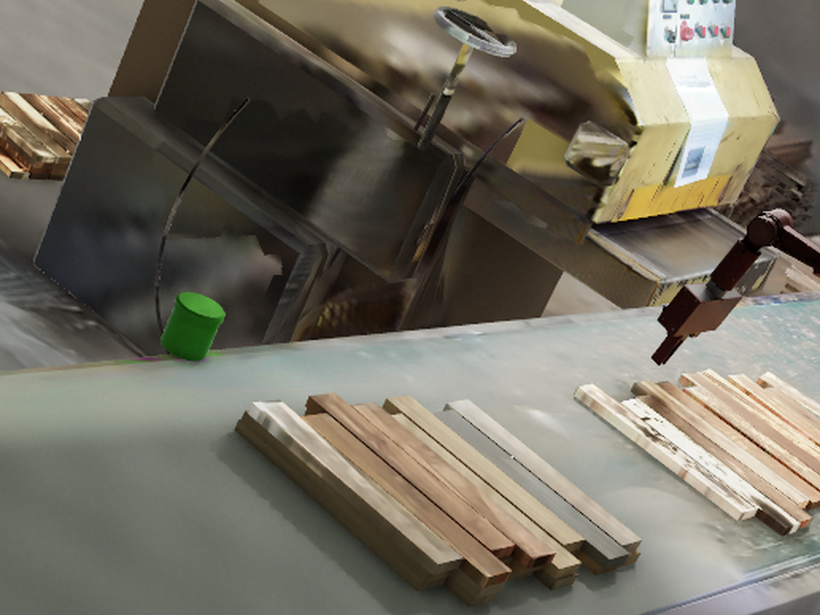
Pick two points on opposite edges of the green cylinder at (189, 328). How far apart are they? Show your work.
Actual size ≈ 9.8 cm
Edges: (176, 357), (205, 297)
Size in pixels = √((205 − 176)² + (357 − 297)²) = 67 px
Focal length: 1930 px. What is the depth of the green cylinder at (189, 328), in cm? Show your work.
Distance = focal length × actual size ÷ size in pixels = 1930 × 9.8 ÷ 67 = 282.3 cm
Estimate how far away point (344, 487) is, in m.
2.529
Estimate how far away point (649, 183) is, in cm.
414.8
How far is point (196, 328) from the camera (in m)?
2.731
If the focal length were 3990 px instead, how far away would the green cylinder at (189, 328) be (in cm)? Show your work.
Distance = focal length × actual size ÷ size in pixels = 3990 × 9.8 ÷ 67 = 583.6 cm
